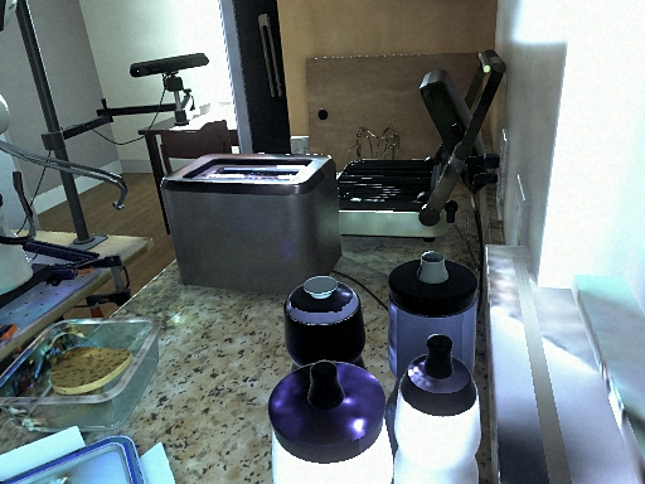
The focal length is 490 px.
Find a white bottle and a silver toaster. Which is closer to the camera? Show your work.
White bottle: at (452, 454), depth ≈ 31.0 cm
Silver toaster: at (217, 213), depth ≈ 77.4 cm
Compare the depths: 31.0 < 77.4
Closer: white bottle
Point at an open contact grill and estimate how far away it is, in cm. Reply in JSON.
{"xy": [365, 194], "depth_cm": 98.5}
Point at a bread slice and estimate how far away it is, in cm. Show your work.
Pixel: (71, 377)
Edges: (51, 370), (122, 370)
Size in the image = 122 − 51 = 71 px
Real size ≈ 9.0 cm
Distance = focal length × real size / size in the image = 490 × 9.0 / 71 = 62.1 cm
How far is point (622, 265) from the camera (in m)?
0.374
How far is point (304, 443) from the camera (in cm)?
27.5
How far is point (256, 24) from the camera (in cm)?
139.5
